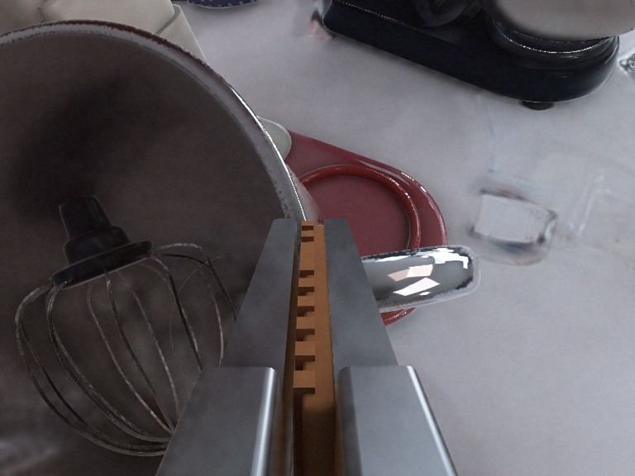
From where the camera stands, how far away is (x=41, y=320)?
248 millimetres

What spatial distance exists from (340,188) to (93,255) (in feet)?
0.609

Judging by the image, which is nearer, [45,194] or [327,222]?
[327,222]

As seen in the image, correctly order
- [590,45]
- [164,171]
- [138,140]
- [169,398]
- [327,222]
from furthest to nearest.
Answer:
[590,45] → [169,398] → [164,171] → [138,140] → [327,222]

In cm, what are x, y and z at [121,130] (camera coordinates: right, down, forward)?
(-10.5, -5.7, 21.0)

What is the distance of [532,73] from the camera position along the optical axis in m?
0.356

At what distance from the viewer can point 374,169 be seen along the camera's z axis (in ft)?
1.071

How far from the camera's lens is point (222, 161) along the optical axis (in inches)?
9.20

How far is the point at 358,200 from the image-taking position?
31.3 centimetres

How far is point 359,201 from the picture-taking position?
12.32 inches

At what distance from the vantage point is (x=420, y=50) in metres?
0.406

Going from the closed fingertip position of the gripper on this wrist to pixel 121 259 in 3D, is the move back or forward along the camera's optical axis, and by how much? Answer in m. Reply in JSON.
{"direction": "forward", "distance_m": 0.134}

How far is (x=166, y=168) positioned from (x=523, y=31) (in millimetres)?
308

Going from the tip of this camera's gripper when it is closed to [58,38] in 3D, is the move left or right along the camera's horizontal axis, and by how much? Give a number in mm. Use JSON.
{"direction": "left", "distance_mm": 93}

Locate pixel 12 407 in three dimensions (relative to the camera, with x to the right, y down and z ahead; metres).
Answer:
(-0.173, 0.096, 0.222)

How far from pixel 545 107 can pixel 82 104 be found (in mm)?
386

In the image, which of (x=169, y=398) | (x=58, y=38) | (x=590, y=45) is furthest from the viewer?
(x=590, y=45)

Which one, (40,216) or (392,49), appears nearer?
(40,216)

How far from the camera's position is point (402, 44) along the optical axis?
16.29 inches

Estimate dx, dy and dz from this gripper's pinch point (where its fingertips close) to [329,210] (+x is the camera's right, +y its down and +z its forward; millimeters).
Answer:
(11, -26, 240)

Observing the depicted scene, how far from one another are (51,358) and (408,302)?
0.799 feet

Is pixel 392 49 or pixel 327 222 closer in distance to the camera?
pixel 327 222

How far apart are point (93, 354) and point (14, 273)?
0.073 m

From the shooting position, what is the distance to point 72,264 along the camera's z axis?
205 mm

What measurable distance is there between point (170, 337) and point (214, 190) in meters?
0.114

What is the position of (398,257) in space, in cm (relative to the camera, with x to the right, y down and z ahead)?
(2.4, 0.6, 11.6)

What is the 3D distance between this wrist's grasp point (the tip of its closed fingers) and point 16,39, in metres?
0.152
